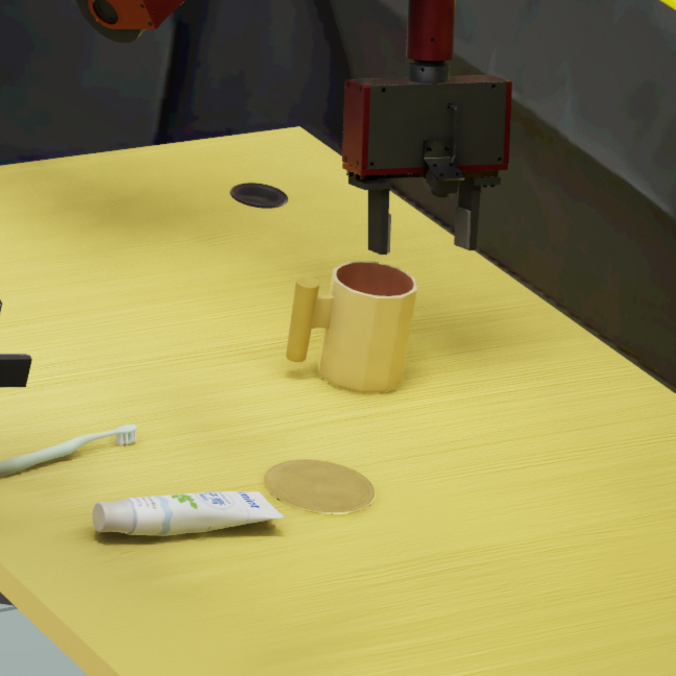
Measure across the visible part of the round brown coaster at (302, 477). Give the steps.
True size ≈ 10.0 cm
Opposite edges: (264, 477), (375, 496)
Size in pixels = √((375 - 264)² + (496 - 477)²) = 113 px
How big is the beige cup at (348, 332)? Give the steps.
True size ≈ 12.2 cm
Opposite edges: (339, 387), (360, 261)
Size in pixels = √((360 - 339)² + (387 - 261)²) = 128 px
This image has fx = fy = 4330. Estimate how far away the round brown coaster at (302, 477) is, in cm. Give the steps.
Depth = focal length × true size / size in pixels = 4330 × 10.0 / 113 = 383.2 cm
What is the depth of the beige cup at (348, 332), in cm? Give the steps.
Depth = focal length × true size / size in pixels = 4330 × 12.2 / 128 = 412.7 cm
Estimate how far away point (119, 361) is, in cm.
402.6
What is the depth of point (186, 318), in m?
4.13
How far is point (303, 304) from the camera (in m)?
3.99
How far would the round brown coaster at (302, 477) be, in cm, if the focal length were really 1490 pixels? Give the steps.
Depth = focal length × true size / size in pixels = 1490 × 10.0 / 113 = 131.9 cm
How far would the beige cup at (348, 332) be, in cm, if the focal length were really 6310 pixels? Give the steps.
Depth = focal length × true size / size in pixels = 6310 × 12.2 / 128 = 601.4 cm
